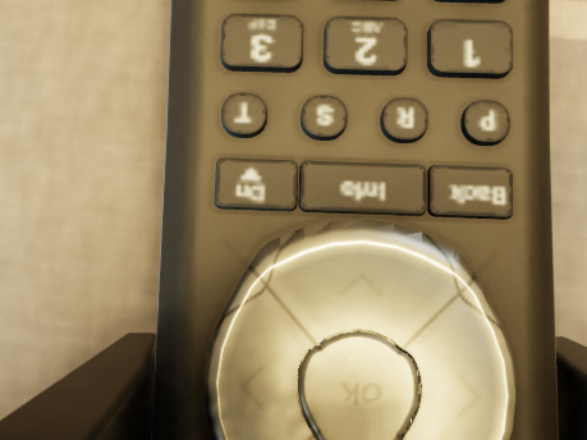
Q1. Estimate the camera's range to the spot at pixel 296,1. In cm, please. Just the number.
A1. 9.9

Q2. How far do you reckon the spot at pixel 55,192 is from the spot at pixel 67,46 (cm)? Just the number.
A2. 2.3

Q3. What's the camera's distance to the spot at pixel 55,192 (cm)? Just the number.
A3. 11.2

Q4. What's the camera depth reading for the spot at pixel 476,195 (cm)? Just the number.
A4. 9.5

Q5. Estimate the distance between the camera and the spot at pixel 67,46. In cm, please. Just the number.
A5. 11.7

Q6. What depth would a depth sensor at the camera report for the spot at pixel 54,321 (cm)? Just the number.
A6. 10.9

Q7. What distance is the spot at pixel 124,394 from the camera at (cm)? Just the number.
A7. 8.3

